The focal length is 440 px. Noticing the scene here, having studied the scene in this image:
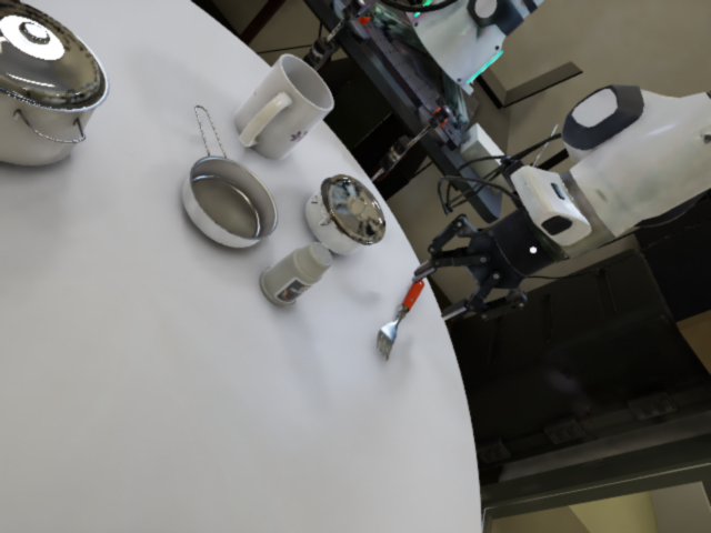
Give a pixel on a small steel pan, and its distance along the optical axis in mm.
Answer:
(207, 195), 442 mm

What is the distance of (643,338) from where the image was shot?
4.108 feet

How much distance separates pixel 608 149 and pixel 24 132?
495 millimetres

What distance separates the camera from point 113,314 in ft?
1.045

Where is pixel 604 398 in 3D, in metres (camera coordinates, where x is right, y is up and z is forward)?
(0.790, -0.417, 1.381)

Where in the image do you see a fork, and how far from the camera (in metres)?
[384,331], 0.544 metres

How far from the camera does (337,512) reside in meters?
0.370

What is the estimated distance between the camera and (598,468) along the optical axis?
57.34 inches

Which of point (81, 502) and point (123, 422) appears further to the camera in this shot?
point (123, 422)

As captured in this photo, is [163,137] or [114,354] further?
[163,137]

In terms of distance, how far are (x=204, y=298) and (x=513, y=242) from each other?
324 millimetres

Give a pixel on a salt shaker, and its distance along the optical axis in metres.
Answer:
[314, 260], 0.400 metres

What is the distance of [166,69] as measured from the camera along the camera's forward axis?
496 mm

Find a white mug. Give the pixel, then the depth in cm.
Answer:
(262, 121), 47.0 cm

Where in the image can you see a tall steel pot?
(53,132)

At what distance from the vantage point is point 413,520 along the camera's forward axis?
427mm

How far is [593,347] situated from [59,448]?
1395 mm

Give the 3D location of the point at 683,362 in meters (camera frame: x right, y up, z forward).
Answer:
(0.934, -0.273, 1.241)

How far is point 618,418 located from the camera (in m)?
1.379

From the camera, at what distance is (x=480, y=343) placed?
5.849 feet

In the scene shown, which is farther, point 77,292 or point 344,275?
point 344,275

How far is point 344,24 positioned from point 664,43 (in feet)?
4.550
